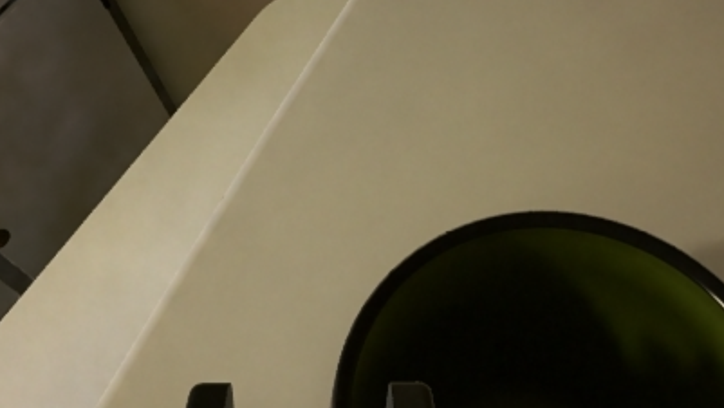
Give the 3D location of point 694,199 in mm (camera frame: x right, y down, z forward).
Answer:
(124, -2, 277)

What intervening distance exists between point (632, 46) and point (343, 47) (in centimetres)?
12.6

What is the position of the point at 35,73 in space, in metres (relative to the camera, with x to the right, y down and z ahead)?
(-0.477, -0.191, 1.030)

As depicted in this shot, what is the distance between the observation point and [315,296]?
10.80 inches

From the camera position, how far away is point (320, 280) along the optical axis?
0.277 metres

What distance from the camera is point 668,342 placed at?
19.8cm

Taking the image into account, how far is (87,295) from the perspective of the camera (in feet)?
2.081

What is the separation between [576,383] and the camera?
9.39 inches

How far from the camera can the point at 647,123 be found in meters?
0.295

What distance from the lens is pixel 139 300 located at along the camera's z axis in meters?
0.625

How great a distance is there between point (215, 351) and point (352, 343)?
13.1 centimetres

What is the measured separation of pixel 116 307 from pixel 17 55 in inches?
21.40

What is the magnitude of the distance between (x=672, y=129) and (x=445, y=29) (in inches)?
4.19

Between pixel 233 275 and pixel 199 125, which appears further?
pixel 199 125

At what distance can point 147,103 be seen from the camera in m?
1.266

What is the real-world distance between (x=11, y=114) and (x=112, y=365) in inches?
23.03

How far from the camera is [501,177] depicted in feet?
0.954

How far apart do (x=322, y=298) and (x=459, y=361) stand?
0.197 feet

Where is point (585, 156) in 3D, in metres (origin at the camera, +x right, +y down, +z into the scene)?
(0.089, -0.019, 0.291)

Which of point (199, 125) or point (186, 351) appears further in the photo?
point (199, 125)
